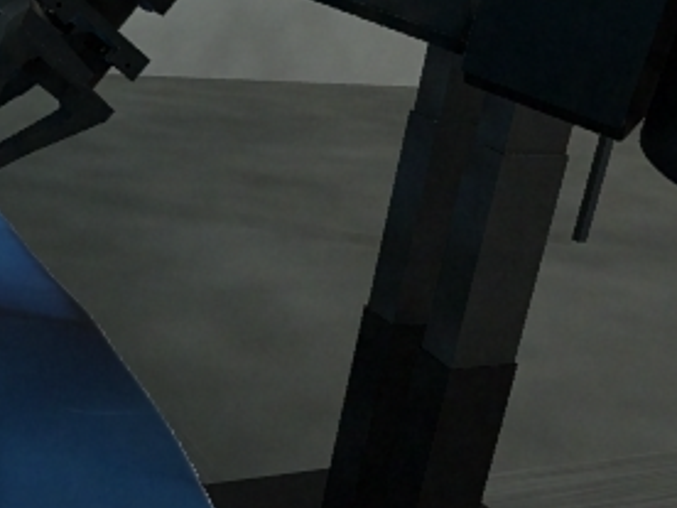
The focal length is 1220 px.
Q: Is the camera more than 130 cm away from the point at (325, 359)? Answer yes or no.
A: Yes.
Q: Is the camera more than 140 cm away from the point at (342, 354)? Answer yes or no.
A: Yes.
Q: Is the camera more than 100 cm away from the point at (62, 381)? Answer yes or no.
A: No.
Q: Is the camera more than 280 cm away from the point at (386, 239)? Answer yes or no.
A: No.
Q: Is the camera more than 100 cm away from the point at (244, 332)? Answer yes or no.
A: Yes.
